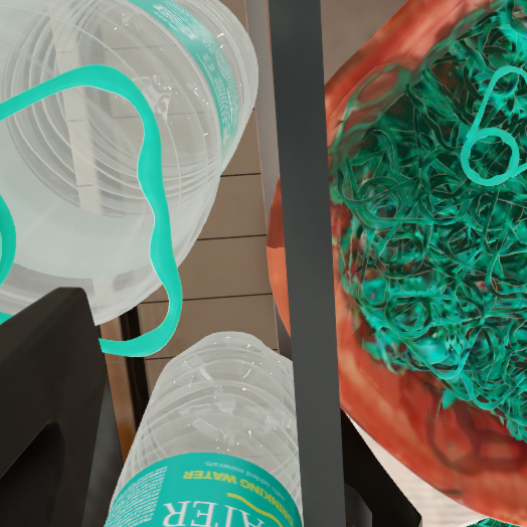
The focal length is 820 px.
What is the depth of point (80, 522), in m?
0.090
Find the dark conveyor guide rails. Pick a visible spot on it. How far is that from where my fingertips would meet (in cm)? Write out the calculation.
Where the fingertips would meet: at (424, 318), depth ~ 9.4 cm
Dark conveyor guide rails: at (298, 219), depth ~ 32.6 cm
Ahead = object depth - fingertip depth = 32.6 - 9.4 = 23.2 cm
Right of the fingertips ~ -3.1 cm
Down from the fingertips ~ -2.1 cm
Total distance = sqrt(ahead**2 + right**2 + down**2) = sqrt(23.2**2 + (-3.1)**2 + (-2.1)**2) = 23.5 cm
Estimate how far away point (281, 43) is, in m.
0.305
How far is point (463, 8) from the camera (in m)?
0.444
